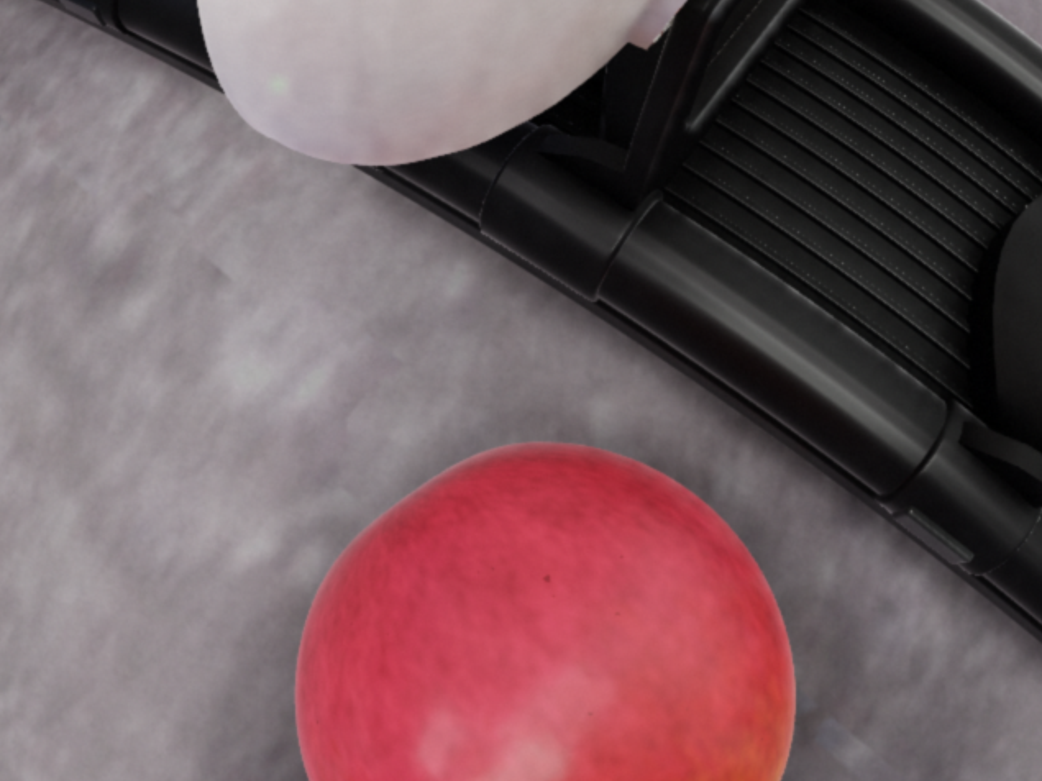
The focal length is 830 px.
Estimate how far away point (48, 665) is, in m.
0.169
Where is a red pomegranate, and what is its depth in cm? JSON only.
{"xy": [604, 765], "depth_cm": 9.1}
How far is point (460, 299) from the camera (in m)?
0.178
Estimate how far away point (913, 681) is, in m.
0.168
